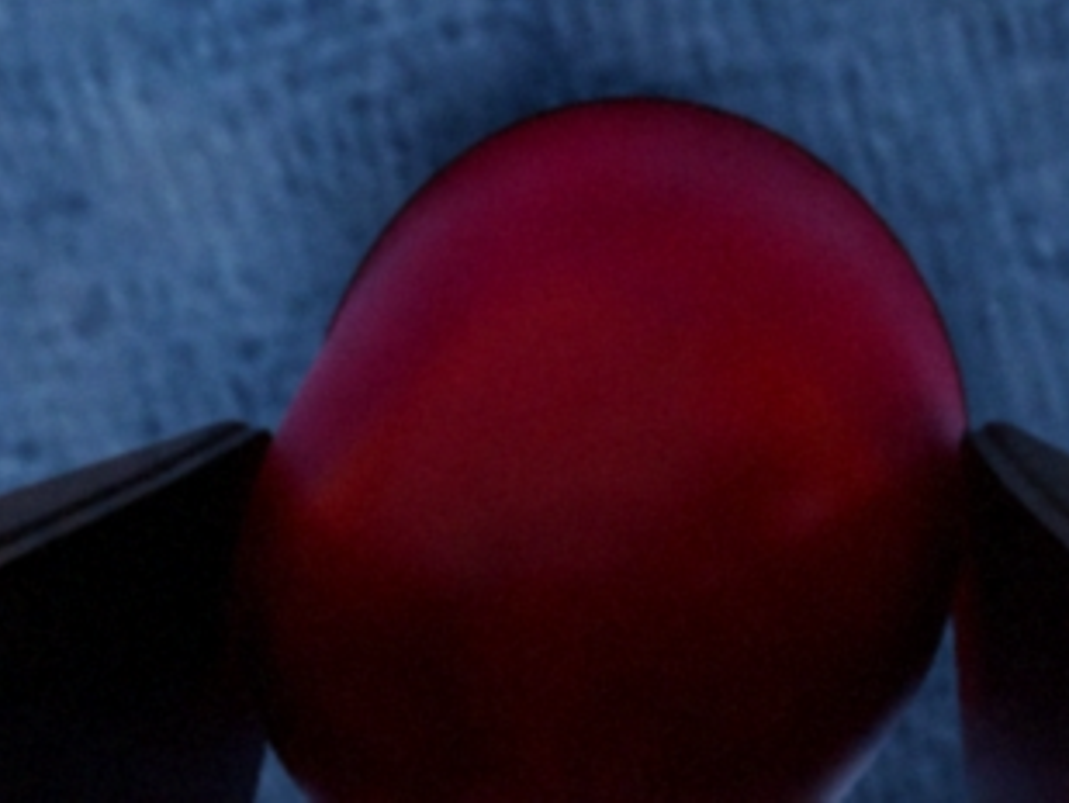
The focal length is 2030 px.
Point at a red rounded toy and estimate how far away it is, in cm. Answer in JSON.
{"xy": [586, 441], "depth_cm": 8.3}
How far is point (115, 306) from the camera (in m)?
0.123
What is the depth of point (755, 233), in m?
0.100
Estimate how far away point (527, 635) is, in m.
0.080
